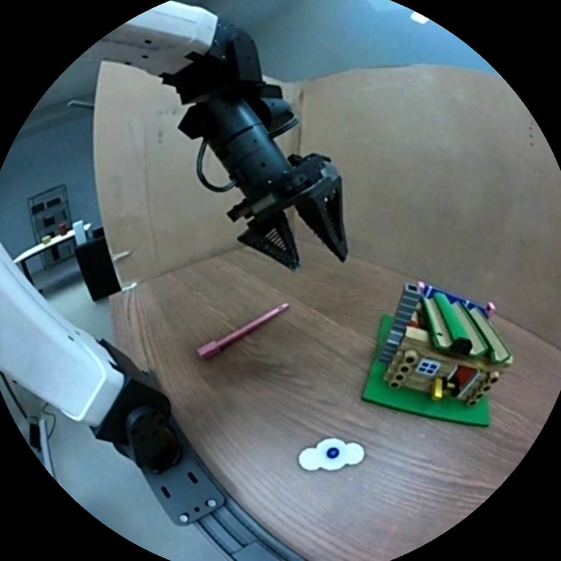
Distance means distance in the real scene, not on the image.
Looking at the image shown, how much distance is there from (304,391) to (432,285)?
22.02 inches

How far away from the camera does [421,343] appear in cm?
22.0

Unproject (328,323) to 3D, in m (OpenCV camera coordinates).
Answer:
(0.103, 0.091, 0.426)

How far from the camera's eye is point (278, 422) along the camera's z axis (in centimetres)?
23.8

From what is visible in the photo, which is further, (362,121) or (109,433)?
(362,121)

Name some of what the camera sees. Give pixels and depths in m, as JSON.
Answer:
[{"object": "green plank", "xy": [459, 333], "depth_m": 0.177}, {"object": "pole", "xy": [203, 350], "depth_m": 0.334}, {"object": "cloud", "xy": [316, 458], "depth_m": 0.185}]

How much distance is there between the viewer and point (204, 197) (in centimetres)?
64.1

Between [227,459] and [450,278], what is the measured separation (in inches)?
28.33

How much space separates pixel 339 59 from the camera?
0.485 meters

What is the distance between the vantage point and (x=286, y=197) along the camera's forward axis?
163mm

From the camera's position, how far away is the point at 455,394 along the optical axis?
19.2 centimetres

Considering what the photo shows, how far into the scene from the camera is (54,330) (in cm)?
6.4

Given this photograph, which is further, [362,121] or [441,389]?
[362,121]

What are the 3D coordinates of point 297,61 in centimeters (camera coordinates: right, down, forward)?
(8.1, -106.2, 60.0)

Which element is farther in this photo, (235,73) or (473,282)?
(473,282)

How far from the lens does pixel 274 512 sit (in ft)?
0.410

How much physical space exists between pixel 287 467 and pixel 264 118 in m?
0.406

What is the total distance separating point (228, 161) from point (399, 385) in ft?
1.193
